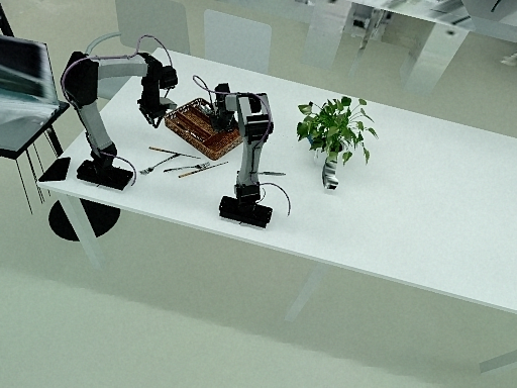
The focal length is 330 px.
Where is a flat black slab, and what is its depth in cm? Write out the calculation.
Pixel: (54, 172)
Edge pixels: (49, 181), (70, 158)
Span in pixels = √((70 - 49)² + (181 - 158)²) = 31 px
Real span ≈ 12.5 cm
Depth = focal length · real span / span in pixels = 330 · 12.5 / 31 = 133.1 cm
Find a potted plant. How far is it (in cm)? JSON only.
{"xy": [331, 149], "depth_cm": 145.6}
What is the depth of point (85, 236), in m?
1.552
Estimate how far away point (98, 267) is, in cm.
179.4
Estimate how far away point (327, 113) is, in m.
1.403
